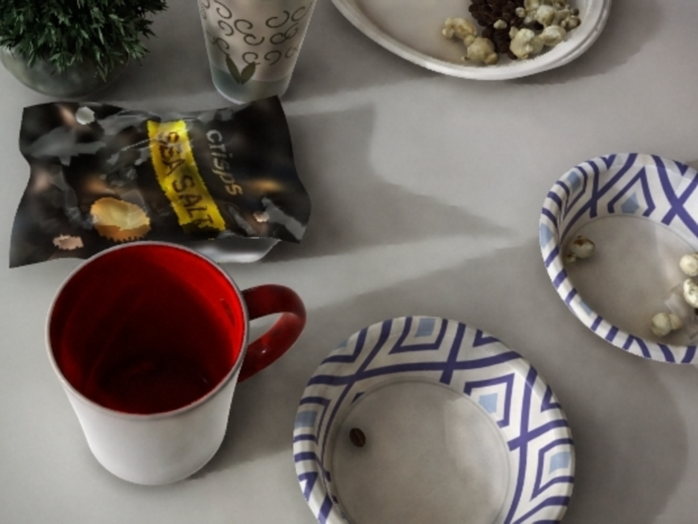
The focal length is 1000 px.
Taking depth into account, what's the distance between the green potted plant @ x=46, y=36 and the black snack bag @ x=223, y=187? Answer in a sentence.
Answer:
The distance from the green potted plant @ x=46, y=36 to the black snack bag @ x=223, y=187 is 130 mm.
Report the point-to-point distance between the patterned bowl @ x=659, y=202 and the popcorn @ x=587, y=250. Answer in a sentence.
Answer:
The distance of the patterned bowl @ x=659, y=202 from the popcorn @ x=587, y=250 is about 68 mm.
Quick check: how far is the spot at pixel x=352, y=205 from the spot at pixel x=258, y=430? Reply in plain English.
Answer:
Straight-line distance, the spot at pixel x=352, y=205 to the spot at pixel x=258, y=430: 165 mm.
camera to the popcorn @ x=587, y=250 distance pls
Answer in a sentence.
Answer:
In this image, the depth of the popcorn @ x=587, y=250 is roughly 630 mm.
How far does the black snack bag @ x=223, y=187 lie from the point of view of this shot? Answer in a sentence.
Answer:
The black snack bag @ x=223, y=187 lies at roughly 578 mm from the camera.
